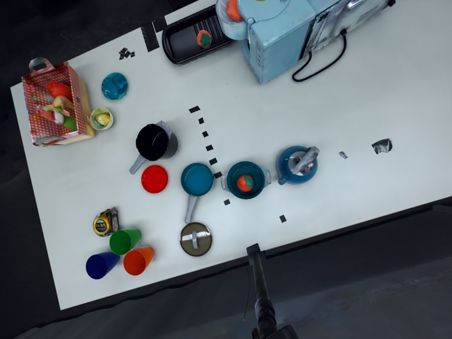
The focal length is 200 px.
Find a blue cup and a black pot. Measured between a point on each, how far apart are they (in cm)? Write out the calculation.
Blue cup: pixel (101, 265), depth ≈ 68.2 cm
Black pot: pixel (158, 144), depth ≈ 70.2 cm
Gap in the image plane ≈ 46.0 cm
Depth gap = 70.2 - 68.2 = 2.0 cm
Distance = √(gap in the image plane² + depth gap²) = √(46.0² + 2.0²) = 46.0 cm
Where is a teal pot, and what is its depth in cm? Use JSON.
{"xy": [242, 167], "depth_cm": 65.9}
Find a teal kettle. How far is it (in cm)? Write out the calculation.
Position in the image: (284, 155)
Opposite edges: (297, 145), (297, 184)
Size in pixels = 184 - 145 = 39 px
Real size ≈ 12.0 cm
Depth = focal length × real size / size in pixels = 200 × 12.0 / 39 = 61.5 cm
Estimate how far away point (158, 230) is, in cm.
69.0
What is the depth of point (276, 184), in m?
0.64
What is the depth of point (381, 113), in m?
0.61
